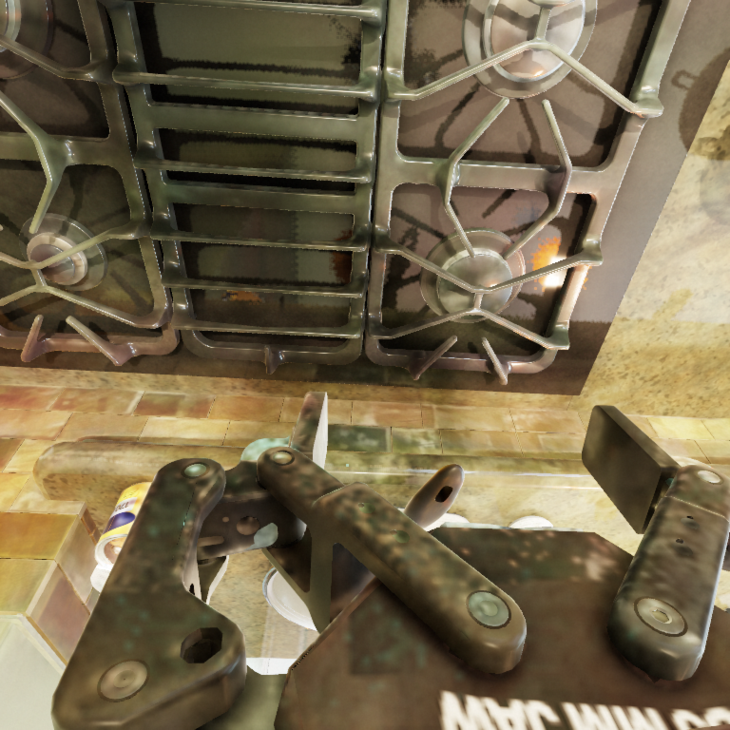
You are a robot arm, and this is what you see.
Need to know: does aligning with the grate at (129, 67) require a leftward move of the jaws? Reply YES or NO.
YES
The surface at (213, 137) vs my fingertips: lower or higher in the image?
higher
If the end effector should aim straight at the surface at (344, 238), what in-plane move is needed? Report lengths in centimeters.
left by 5.6 centimetres and up by 2.3 centimetres
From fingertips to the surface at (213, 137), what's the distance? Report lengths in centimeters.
39.3 centimetres
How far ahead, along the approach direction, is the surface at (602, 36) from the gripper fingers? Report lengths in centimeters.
30.8 centimetres
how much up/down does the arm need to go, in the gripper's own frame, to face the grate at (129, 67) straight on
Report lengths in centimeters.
up by 16.2 centimetres
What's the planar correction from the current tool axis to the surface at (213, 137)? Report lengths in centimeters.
left by 17.4 centimetres and up by 11.6 centimetres
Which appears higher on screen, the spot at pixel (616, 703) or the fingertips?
the fingertips
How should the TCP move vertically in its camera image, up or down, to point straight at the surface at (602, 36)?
up
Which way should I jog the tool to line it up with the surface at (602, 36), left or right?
right
